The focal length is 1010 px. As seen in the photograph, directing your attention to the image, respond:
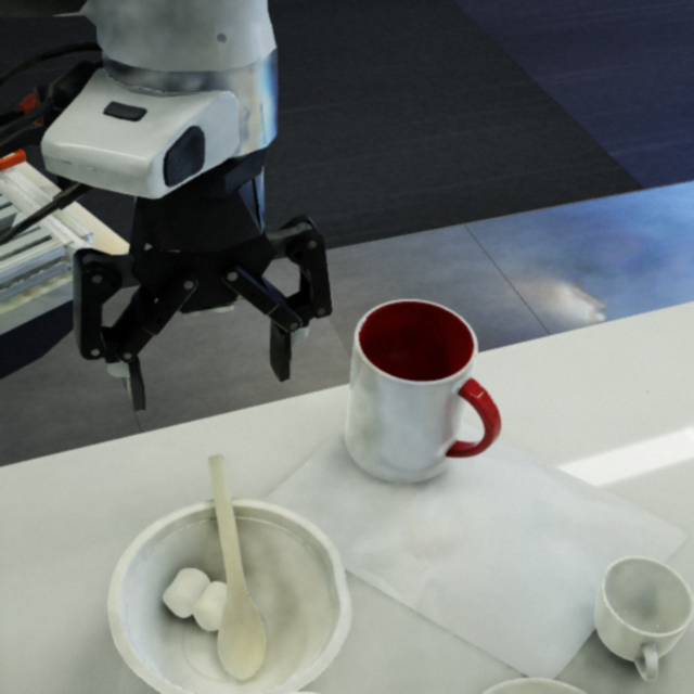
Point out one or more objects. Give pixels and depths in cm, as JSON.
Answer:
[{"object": "marshmallow", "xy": [209, 601], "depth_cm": 67.0}, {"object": "spoon", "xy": [243, 659], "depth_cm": 66.5}, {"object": "small white cup", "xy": [628, 605], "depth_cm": 71.5}]

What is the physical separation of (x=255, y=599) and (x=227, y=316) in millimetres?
1507

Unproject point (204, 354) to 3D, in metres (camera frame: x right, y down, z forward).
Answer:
(-0.296, 0.015, 2.087)

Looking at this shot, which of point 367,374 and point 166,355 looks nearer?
point 367,374

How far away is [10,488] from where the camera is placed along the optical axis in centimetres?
75.2

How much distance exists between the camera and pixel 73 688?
0.65m

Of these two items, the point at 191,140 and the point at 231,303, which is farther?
the point at 231,303

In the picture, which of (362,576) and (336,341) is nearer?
(362,576)

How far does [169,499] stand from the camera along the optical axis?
758 mm

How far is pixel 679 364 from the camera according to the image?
0.92 m

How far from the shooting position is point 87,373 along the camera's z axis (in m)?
2.02

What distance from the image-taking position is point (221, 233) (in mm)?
531

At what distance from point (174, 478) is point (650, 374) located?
1.417 feet

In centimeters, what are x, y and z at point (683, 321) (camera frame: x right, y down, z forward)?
(32.1, -2.4, 96.0)

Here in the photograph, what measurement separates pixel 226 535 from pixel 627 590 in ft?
0.94

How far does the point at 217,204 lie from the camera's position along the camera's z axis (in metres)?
0.52

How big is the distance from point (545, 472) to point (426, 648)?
0.19m

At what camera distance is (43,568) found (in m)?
0.70
